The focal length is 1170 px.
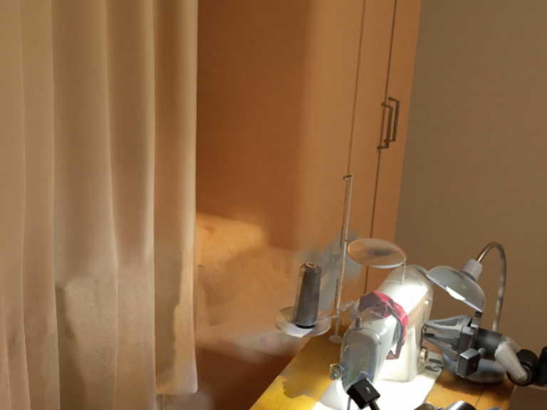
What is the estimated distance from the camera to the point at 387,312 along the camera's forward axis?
6.980 ft

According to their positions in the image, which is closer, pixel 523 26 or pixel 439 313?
pixel 523 26

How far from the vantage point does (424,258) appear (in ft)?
12.240

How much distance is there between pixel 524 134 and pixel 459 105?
0.211 m

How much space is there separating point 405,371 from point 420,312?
0.404ft

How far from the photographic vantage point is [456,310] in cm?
376.3

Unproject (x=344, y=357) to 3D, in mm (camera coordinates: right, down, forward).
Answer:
(126, 272, 2090)

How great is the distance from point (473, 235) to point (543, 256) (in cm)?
22.4

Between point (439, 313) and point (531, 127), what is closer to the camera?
point (531, 127)

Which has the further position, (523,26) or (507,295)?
(507,295)

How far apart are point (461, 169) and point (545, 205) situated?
10.82 inches

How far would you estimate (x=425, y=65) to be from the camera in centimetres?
350.5

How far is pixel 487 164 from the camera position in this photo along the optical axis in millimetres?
3559

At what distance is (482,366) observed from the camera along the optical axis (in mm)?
2325

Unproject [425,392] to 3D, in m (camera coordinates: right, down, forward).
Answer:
(0.293, 0.362, 2.262)

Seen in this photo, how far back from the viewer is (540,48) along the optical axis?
3388 millimetres

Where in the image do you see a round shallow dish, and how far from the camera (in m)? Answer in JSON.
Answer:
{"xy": [382, 253], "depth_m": 2.274}

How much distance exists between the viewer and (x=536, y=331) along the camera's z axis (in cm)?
370.8
